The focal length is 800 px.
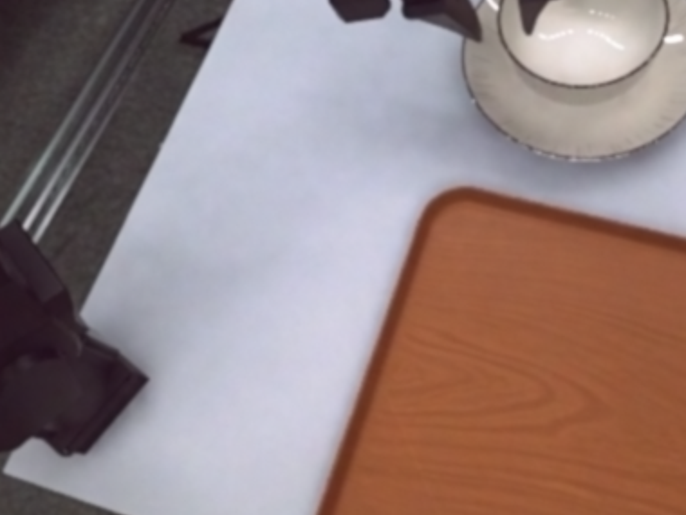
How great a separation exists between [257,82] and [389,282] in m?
0.205

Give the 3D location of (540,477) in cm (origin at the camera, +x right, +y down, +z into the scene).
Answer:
(12.2, 13.5, 49.2)

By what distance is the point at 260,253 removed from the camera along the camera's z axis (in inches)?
23.40

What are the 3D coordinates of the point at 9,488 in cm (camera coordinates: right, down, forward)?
(-46.9, 32.8, 127.7)

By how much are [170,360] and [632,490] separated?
318 mm

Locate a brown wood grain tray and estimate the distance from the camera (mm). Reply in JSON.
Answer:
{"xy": [661, 494], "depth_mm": 471}

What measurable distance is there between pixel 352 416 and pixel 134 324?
7.01 inches

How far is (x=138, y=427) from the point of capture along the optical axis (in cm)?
57.2

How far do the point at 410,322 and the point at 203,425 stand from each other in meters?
0.152

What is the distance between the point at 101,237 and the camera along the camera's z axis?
138.9cm

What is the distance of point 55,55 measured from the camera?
1.547 m

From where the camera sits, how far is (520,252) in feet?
1.778

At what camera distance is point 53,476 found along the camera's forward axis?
0.575 meters

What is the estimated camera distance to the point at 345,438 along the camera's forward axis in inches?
20.46

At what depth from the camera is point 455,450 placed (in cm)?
51.0
